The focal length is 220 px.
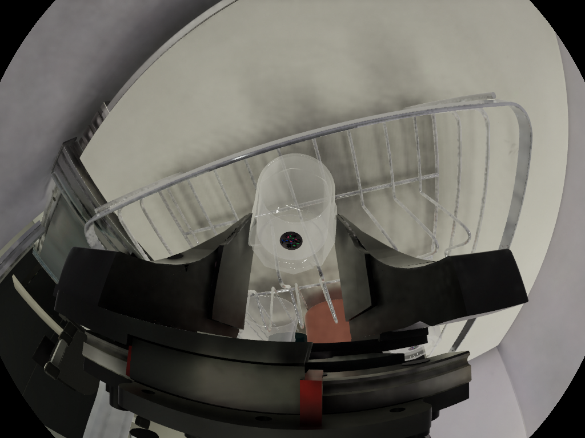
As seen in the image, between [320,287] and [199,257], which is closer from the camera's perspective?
[199,257]

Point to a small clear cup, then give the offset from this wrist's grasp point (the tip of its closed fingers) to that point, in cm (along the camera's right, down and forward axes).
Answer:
(296, 188), offset (0.2, -1.3, -1.9)

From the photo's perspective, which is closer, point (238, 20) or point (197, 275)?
point (197, 275)

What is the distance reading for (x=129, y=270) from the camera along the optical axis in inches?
1.53

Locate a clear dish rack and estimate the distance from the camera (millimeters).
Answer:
[152, 187], 101 millimeters

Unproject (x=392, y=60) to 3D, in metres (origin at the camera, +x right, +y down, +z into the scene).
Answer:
(0.089, -0.141, 0.148)

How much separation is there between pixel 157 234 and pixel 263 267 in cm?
14.0

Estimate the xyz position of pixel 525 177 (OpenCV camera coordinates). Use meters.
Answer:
(0.138, -0.025, 0.078)

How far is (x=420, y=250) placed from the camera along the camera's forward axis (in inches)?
10.14

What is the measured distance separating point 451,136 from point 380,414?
246 millimetres

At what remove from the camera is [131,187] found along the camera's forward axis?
0.228m

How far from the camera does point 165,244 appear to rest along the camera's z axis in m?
0.200

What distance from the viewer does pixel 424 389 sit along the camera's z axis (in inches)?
0.97

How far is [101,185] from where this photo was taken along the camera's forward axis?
0.227 m

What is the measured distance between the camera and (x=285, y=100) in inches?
6.95

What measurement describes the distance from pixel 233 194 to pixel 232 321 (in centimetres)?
15.4

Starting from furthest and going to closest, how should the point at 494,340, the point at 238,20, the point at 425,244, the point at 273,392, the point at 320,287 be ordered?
the point at 494,340
the point at 320,287
the point at 425,244
the point at 238,20
the point at 273,392

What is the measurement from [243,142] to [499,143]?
29.3cm

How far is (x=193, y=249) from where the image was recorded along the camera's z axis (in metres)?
0.087
